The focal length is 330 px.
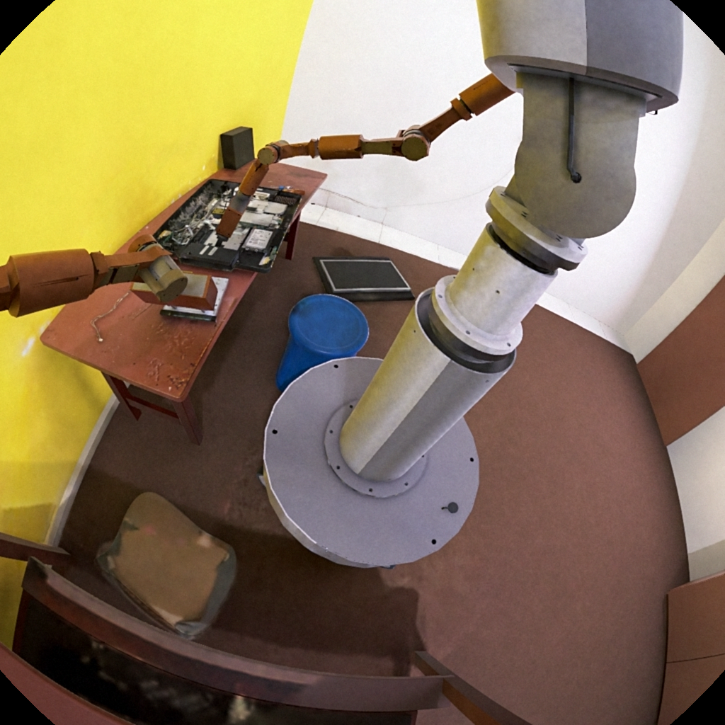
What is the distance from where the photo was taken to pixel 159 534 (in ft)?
2.404

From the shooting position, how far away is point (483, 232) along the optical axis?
1.078 feet

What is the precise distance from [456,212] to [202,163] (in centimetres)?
158.9

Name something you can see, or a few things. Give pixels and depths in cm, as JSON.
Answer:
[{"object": "black screen panel", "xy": [351, 272], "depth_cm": 165.4}, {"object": "black box", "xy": [233, 152], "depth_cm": 109.2}]

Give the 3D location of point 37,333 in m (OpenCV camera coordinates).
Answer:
(-0.785, -0.069, 0.510)

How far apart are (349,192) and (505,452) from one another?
71.42 inches

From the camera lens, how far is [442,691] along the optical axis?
0.463 m

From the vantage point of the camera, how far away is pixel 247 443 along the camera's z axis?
1012mm

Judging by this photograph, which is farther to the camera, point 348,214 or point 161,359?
point 348,214

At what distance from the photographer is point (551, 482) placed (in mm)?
1234

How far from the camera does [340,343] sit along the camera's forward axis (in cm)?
108.2

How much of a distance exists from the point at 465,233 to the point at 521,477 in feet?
5.342

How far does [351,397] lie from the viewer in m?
0.816

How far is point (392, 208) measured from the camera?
2030 mm

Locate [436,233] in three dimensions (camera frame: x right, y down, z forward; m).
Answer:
(0.515, -0.895, 2.124)

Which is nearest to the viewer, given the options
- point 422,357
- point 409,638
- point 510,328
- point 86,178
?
point 510,328

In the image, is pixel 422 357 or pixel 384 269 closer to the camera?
pixel 422 357

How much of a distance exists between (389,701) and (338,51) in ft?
8.625
